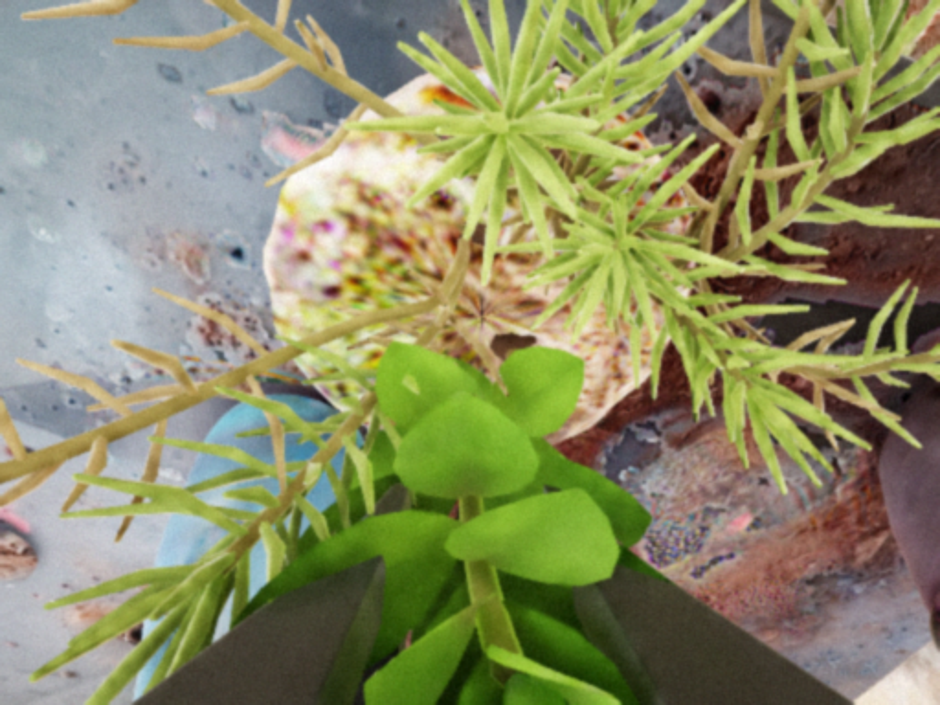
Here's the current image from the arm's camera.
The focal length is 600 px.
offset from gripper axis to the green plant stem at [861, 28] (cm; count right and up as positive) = 6.8, 8.2
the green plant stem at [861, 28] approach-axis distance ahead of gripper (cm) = 3.0
